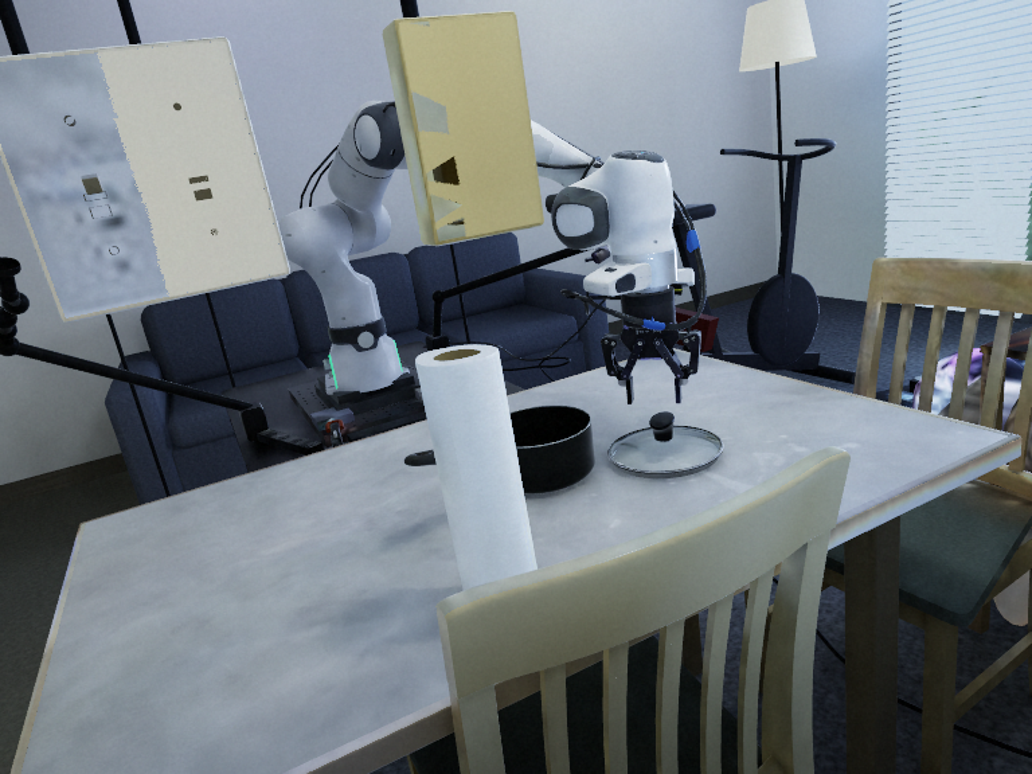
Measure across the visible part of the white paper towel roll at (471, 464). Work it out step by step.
Actual span ≈ 8.1 cm
Opposite edges: (438, 472), (517, 455)
Span in pixels = √((517 − 438)² + (472 − 455)²) = 81 px
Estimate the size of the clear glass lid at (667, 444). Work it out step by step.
Actual span ≈ 16.6 cm
Opposite edges: (611, 444), (722, 444)
Span in pixels = 722 − 611 = 111 px
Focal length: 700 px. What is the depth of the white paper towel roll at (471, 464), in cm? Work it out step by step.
Distance = focal length × actual span / span in pixels = 700 × 8.1 / 81 = 70.0 cm
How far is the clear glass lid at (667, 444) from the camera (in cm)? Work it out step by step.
Distance = focal length × actual span / span in pixels = 700 × 16.6 / 111 = 104.7 cm
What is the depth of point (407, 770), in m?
1.52
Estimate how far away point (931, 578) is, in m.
1.15
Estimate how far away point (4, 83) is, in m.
0.30
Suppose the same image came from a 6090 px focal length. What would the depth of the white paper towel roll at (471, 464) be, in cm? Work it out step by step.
Distance = focal length × actual span / span in pixels = 6090 × 8.1 / 81 = 609.0 cm
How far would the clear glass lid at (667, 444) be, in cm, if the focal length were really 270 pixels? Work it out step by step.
Distance = focal length × actual span / span in pixels = 270 × 16.6 / 111 = 40.4 cm
